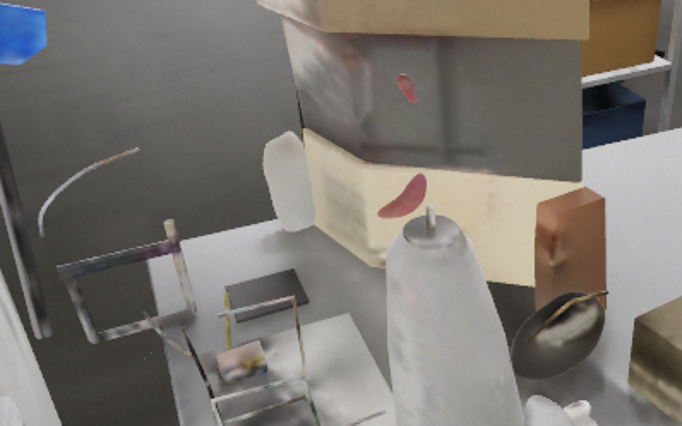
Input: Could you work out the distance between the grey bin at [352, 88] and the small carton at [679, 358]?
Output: Estimated: 36.6 cm.
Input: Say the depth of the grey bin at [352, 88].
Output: That's 72.3 cm.
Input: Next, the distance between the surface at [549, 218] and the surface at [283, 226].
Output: They're about 33.7 cm apart.
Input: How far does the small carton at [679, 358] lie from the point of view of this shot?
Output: The depth is 57.1 cm.
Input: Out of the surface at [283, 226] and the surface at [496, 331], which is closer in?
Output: That's the surface at [496, 331].
